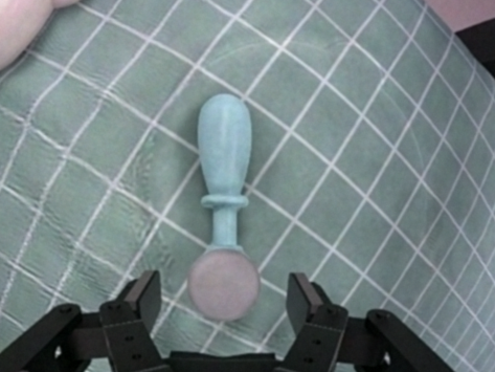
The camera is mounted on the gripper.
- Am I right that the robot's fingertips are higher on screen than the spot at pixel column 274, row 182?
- No.
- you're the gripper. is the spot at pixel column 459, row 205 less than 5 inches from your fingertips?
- No.
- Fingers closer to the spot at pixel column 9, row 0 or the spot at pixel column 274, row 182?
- The spot at pixel column 274, row 182.
